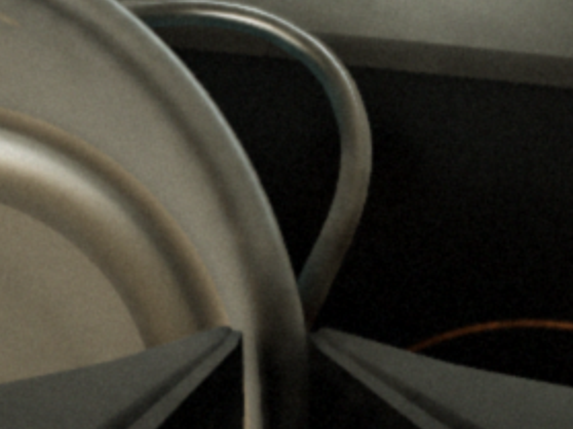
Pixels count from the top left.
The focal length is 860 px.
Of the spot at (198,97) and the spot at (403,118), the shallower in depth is the spot at (198,97).
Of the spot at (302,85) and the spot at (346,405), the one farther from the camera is the spot at (302,85).
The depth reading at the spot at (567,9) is six inches.
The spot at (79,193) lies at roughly six inches from the camera.
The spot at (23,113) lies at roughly five inches from the camera.
